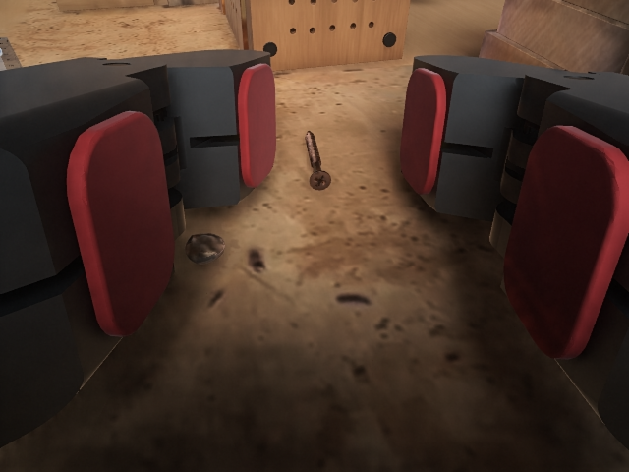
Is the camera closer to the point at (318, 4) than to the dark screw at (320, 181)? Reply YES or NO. NO
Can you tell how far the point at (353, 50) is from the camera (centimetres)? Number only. 25.4
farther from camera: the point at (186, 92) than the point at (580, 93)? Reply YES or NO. YES
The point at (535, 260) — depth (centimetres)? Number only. 7.7
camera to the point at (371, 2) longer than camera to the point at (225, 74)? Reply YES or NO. YES
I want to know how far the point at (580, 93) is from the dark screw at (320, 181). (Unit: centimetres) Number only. 9.6
